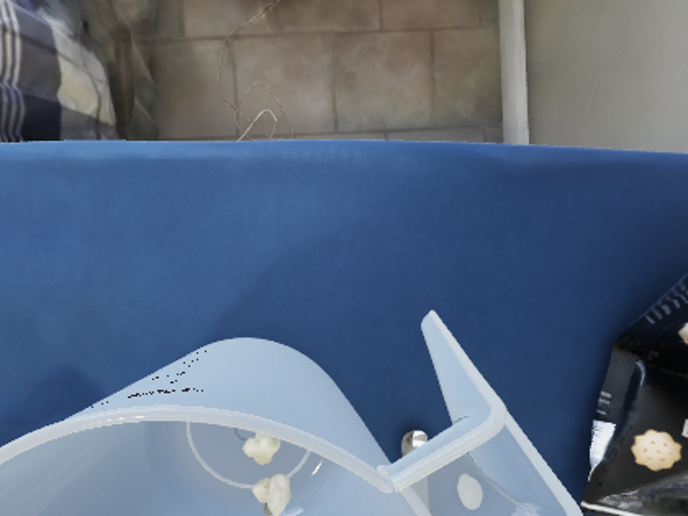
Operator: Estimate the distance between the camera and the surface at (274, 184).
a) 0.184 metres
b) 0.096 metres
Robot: a) 0.184 metres
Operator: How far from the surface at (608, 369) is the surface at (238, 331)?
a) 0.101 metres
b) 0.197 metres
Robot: b) 0.197 metres
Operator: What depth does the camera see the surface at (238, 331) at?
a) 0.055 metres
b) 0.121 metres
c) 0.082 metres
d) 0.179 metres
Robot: d) 0.179 metres
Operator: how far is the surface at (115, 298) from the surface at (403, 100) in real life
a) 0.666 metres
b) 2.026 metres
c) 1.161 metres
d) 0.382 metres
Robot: c) 1.161 metres
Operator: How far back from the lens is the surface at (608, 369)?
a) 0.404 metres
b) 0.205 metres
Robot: b) 0.205 metres
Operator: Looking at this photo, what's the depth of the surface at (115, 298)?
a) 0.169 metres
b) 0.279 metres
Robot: a) 0.169 metres
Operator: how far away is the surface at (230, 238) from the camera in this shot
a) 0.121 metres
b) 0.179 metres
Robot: b) 0.179 metres
